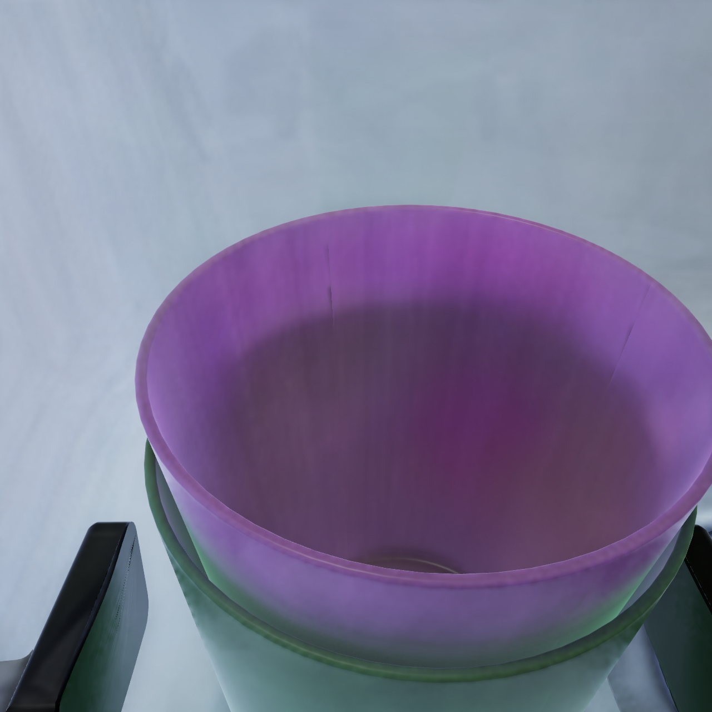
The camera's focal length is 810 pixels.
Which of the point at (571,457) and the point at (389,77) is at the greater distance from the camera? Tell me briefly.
The point at (389,77) lies farther out.

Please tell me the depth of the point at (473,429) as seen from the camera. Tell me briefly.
Close to 15.5 centimeters.

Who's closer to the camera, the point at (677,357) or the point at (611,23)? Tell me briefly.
The point at (677,357).

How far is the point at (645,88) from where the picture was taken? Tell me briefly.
Looks like 22.4 centimeters.

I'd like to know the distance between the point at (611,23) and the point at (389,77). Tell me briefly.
I get 6.0 centimeters.

